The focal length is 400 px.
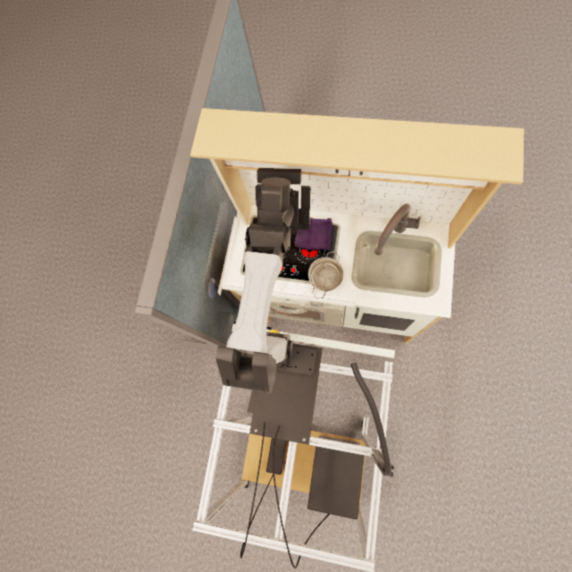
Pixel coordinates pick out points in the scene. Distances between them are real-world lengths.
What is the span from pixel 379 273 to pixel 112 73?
2.057 m

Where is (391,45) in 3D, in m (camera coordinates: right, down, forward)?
(0.561, -1.287, 2.137)

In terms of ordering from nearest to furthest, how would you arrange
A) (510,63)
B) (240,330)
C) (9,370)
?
1. (240,330)
2. (9,370)
3. (510,63)

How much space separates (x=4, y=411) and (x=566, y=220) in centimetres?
268.8

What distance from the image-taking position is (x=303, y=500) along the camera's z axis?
5.242ft

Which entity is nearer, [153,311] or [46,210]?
[153,311]

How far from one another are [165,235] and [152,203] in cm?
114.8

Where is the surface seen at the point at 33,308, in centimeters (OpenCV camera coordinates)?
(-123.8, 11.2, 196.0)

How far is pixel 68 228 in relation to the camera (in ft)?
6.759

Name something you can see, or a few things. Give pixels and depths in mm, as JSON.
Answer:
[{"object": "round metal container", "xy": [321, 269], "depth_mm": 1172}, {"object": "purple folded cloth", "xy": [321, 226], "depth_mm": 1189}]

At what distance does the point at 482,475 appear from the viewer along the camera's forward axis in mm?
1550

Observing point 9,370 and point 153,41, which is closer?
point 9,370

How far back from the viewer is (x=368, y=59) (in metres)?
2.129

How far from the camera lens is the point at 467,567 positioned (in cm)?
147.6

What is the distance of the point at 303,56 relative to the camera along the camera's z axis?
218.2cm

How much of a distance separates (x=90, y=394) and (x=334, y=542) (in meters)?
1.215

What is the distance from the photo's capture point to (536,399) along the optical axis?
1.601m

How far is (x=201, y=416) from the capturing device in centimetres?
173.1
